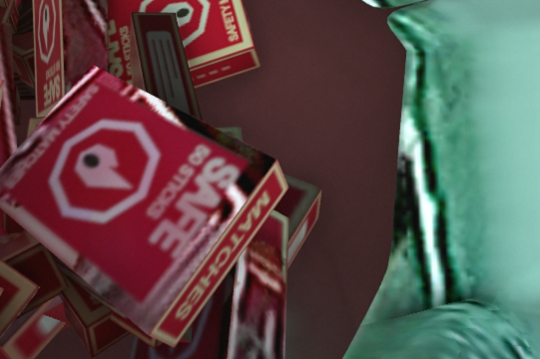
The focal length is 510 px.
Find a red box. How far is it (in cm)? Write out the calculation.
Pixel: (170, 237)
Endpoints: (74, 272), (204, 121)
Span in the image = sqrt((204 - 74)^2 + (272 - 121)^2) = 199 px
Physical span ≈ 5.7 cm
Depth = focal length * physical span / span in the image = 510 * 5.7 / 199 = 14.6 cm
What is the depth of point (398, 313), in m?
0.13
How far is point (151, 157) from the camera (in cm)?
15.3
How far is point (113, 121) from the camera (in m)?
0.16
